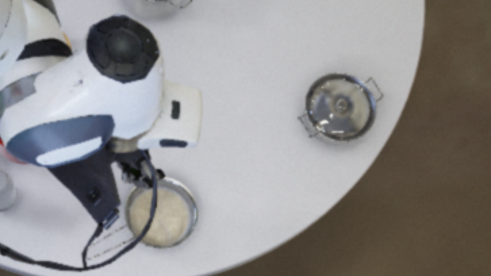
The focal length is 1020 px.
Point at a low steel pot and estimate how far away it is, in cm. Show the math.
Location: (334, 142)
Endpoints: (327, 144), (351, 74)
Apparent size = √((351 - 327)² + (144 - 74)²) = 74 px
Real size ≈ 10.3 cm
Depth = focal length × real size / apparent size = 1020 × 10.3 / 74 = 142.0 cm
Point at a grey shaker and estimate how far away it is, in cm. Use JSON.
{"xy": [0, 202], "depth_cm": 134.5}
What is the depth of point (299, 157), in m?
1.437
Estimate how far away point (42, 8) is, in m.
1.021
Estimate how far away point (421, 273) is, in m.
2.188
